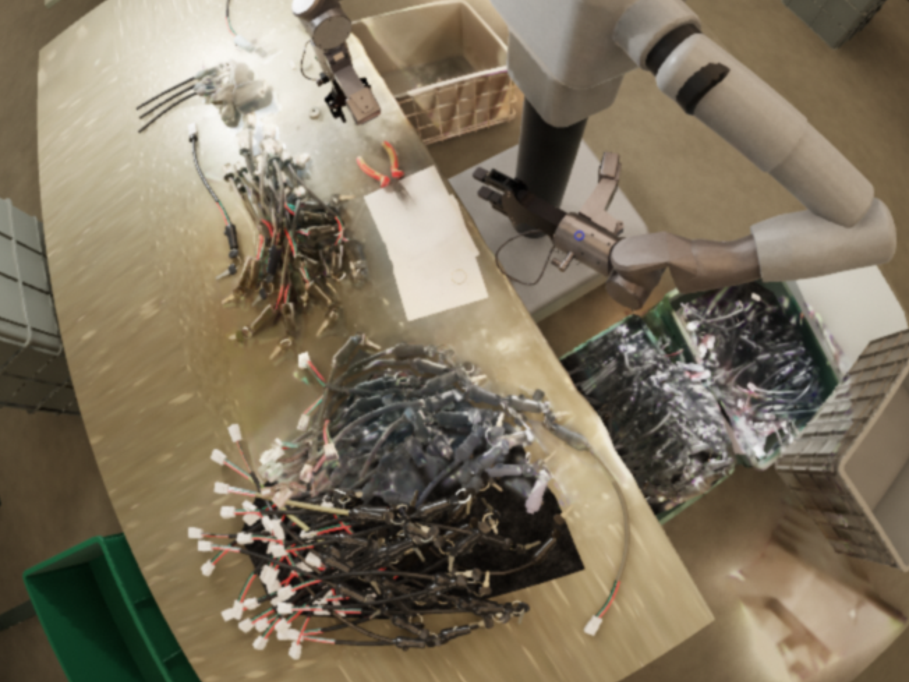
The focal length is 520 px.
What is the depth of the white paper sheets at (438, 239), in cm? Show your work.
Physical span ≈ 14.9 cm
Opposite edges: (389, 257), (466, 229)
Span in pixels = √((466 - 389)² + (257 - 229)²) = 82 px
Distance from the camera = focal length · physical span / span in pixels = 520 · 14.9 / 82 = 94.5 cm
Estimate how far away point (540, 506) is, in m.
0.820
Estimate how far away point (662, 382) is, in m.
1.237
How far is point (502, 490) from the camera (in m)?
0.789
